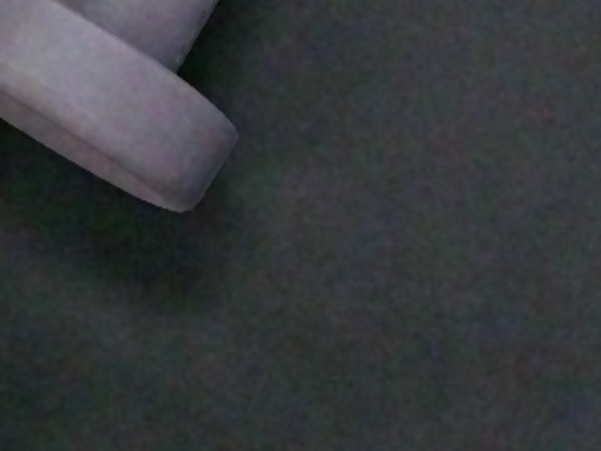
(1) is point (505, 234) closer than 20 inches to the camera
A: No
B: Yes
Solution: B
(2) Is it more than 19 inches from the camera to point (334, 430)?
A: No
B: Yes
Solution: A
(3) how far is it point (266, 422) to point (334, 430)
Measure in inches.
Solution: 0.3 inches
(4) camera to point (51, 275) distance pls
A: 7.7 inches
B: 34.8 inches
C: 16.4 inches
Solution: A
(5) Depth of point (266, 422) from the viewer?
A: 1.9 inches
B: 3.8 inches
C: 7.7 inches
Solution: C
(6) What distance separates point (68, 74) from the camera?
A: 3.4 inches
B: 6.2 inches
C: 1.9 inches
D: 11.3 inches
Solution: B
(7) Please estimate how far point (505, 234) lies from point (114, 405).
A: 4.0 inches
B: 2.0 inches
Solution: B
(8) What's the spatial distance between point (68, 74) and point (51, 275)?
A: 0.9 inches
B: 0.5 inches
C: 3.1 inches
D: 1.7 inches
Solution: D
